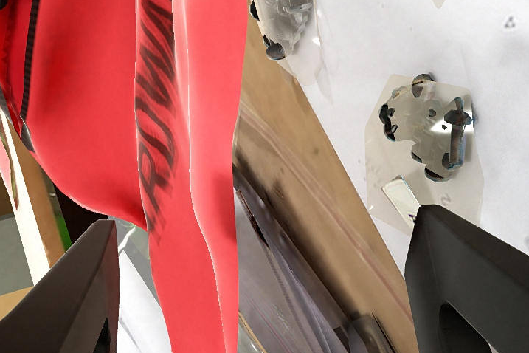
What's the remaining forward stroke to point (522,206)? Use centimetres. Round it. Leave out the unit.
12
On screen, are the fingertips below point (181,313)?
no
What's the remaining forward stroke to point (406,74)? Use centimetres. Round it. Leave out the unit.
19
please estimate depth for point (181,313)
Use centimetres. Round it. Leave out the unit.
15
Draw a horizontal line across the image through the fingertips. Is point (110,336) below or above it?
below
